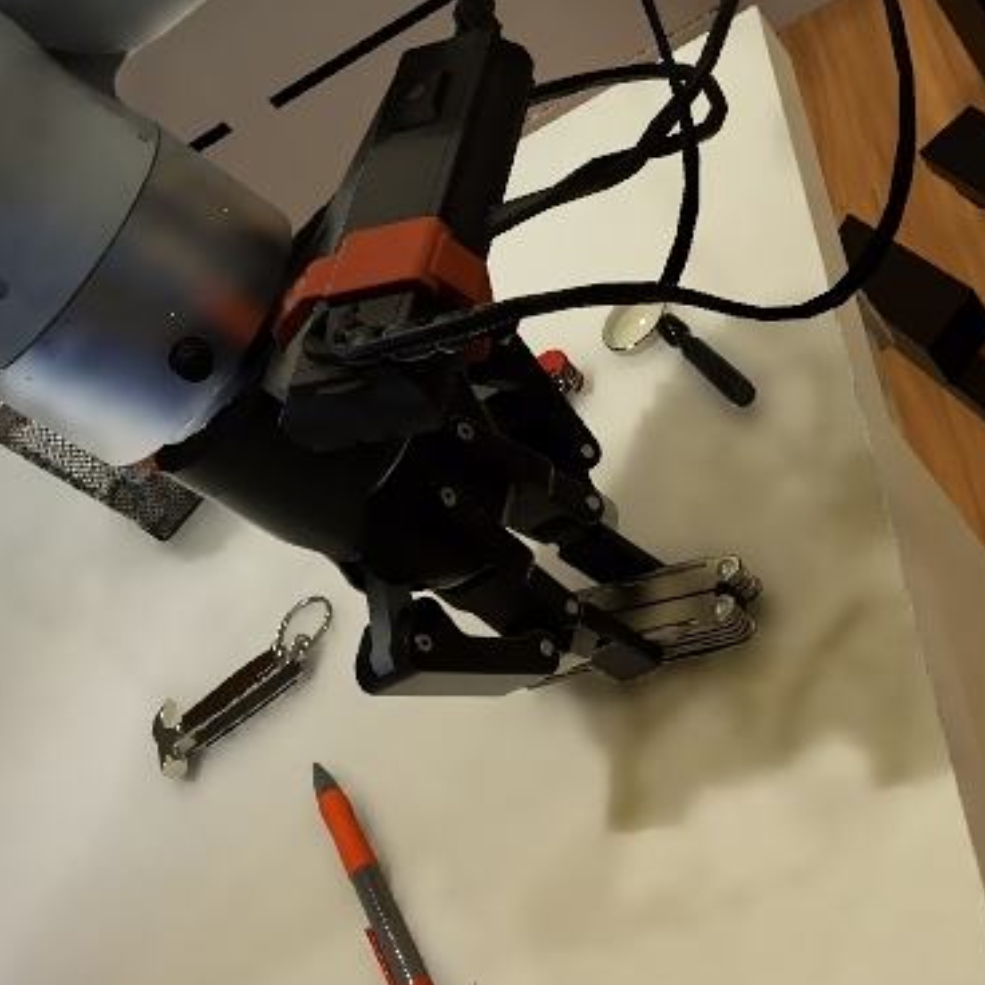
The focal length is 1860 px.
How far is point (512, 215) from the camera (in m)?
0.50
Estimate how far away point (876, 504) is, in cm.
62.1
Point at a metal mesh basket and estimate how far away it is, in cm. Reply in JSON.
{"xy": [156, 517], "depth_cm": 84.1}
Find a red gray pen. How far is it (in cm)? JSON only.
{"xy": [360, 857], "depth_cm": 62.4}
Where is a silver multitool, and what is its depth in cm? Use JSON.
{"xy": [662, 600], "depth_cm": 62.0}
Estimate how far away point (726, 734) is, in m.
0.59
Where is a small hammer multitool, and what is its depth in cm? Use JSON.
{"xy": [202, 718], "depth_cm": 70.9}
